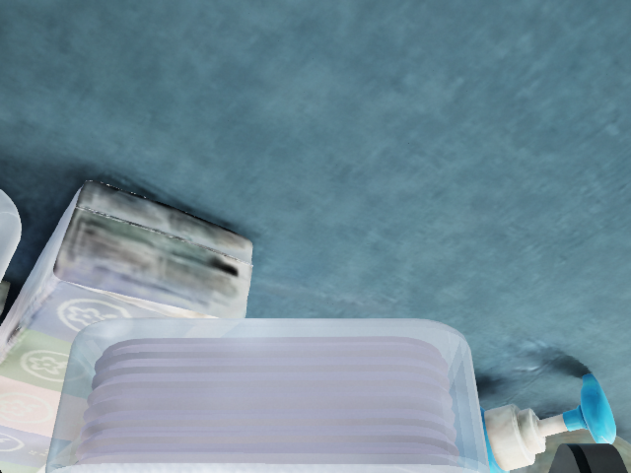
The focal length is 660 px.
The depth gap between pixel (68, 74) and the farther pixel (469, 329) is 133 mm.
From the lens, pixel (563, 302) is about 347 mm away.
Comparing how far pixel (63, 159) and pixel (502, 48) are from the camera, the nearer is pixel (502, 48).
